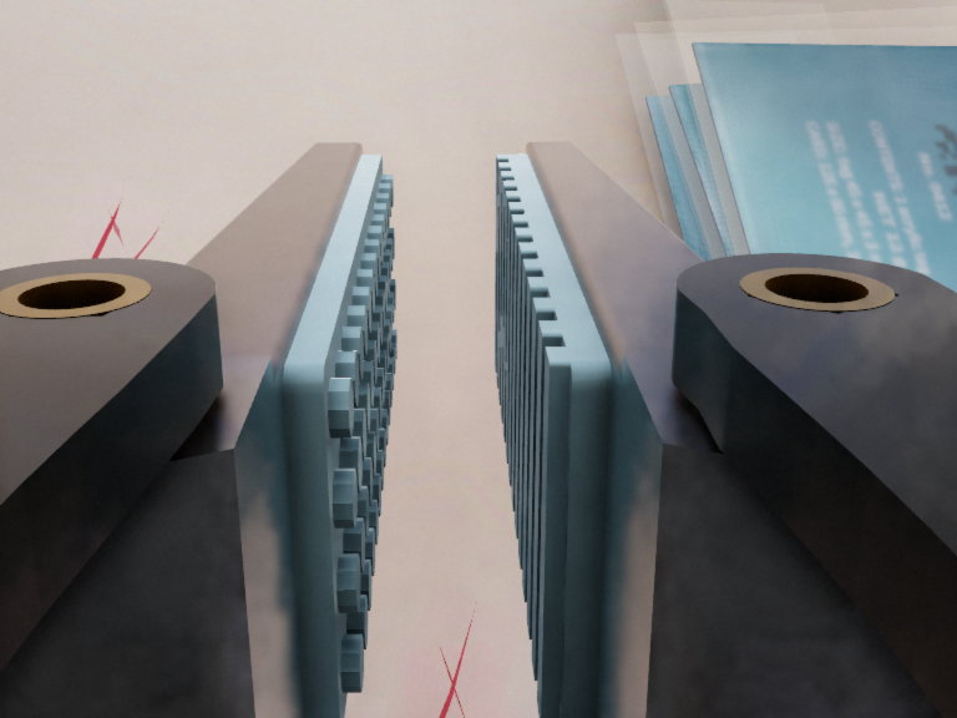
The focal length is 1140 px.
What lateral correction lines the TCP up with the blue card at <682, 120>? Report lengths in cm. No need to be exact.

4 centimetres right.

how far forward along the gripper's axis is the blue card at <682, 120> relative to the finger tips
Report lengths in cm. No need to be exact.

Approximately 7 centimetres.

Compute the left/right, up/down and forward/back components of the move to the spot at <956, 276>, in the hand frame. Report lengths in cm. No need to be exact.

8 centimetres right, 2 centimetres down, 5 centimetres forward.

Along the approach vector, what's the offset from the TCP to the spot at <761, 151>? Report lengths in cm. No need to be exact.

Approximately 6 centimetres.

